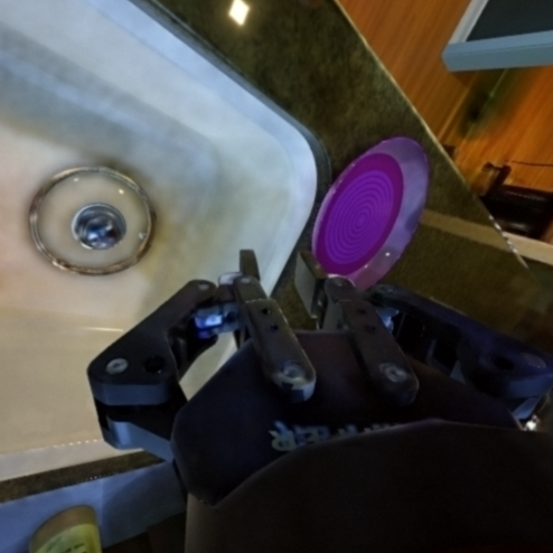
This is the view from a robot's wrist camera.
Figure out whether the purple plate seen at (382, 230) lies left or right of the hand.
Right.
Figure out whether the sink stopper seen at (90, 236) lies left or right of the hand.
Left.
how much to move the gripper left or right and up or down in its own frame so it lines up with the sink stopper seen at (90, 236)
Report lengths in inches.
You'd move 8 in left and 2 in down.
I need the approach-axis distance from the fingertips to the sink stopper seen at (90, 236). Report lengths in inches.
Around 8 in forward.
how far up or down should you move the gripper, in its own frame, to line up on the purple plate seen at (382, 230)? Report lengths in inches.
Shift 2 in down.
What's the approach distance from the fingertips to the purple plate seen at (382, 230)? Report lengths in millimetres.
201 mm in the pointing direction.
